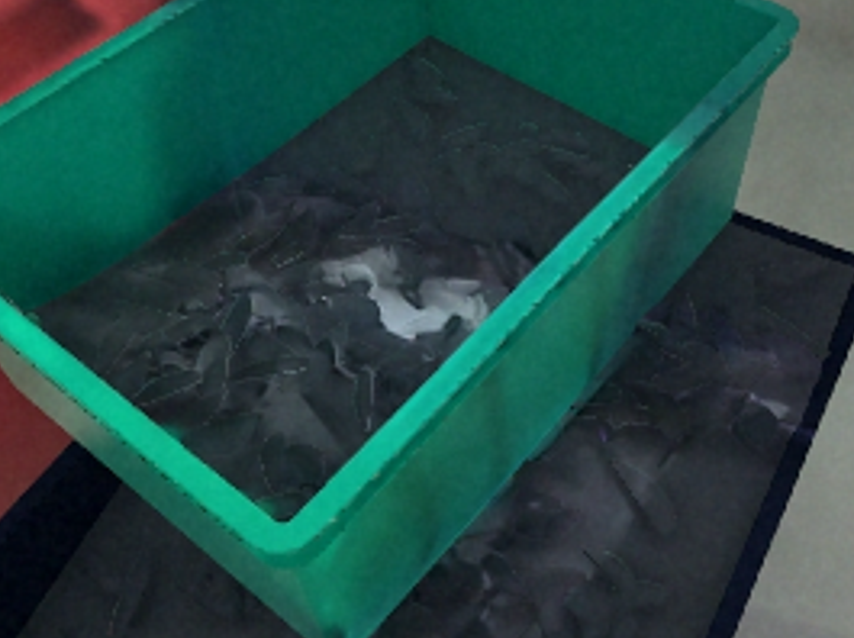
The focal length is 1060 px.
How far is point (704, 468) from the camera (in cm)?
83.9
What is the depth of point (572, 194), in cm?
96.2
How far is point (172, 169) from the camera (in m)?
0.90
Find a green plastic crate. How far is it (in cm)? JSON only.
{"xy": [323, 307], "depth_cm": 86.5}
